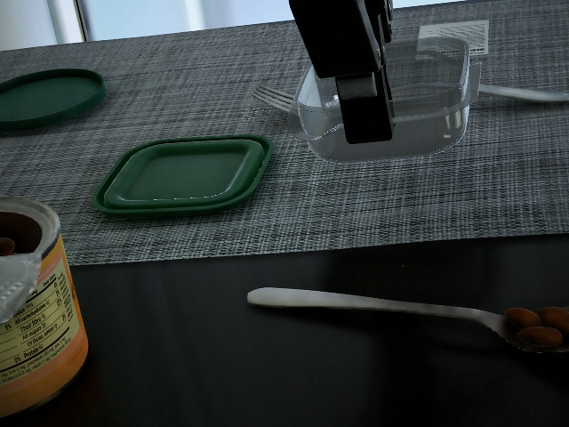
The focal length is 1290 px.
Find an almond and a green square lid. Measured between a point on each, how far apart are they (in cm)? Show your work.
Almond: at (523, 319), depth ≈ 51.1 cm
Green square lid: at (162, 187), depth ≈ 68.7 cm
Gap across the image ≈ 16.9 cm
Depth gap = 68.7 − 51.1 = 17.6 cm
Straight-line distance = √(gap across the image² + depth gap²) = √(16.9² + 17.6²) = 24.4 cm
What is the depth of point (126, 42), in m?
0.923
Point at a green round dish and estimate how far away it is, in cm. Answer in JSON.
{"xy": [41, 107], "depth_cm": 82.6}
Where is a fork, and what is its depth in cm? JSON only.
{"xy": [509, 94], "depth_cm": 71.4}
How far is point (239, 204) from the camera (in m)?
0.658
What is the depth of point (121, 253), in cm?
63.5
